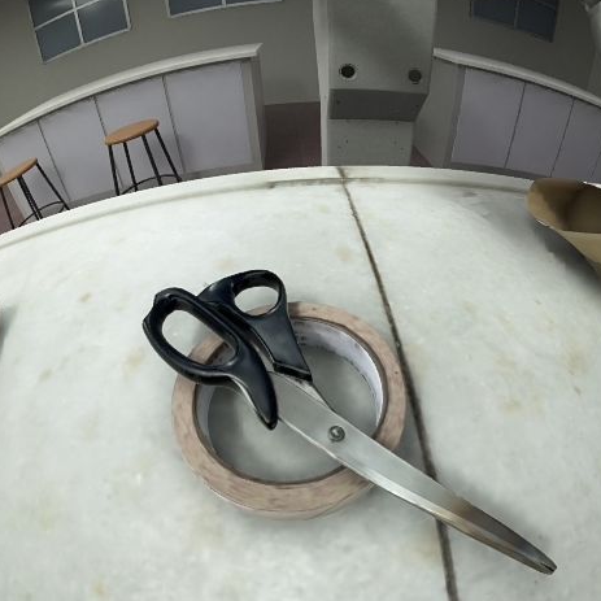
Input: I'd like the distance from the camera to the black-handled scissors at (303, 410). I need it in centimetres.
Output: 12.0cm
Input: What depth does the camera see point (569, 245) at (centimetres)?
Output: 24.3cm
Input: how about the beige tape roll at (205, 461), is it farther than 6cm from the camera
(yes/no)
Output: yes
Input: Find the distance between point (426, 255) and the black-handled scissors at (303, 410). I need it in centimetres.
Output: 15.3cm
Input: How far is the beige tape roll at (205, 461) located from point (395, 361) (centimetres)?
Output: 8.6cm
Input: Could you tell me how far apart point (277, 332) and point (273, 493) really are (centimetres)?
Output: 6.4cm
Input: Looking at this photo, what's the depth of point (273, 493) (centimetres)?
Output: 10.6cm
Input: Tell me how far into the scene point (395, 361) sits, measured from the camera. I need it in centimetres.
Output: 14.2cm
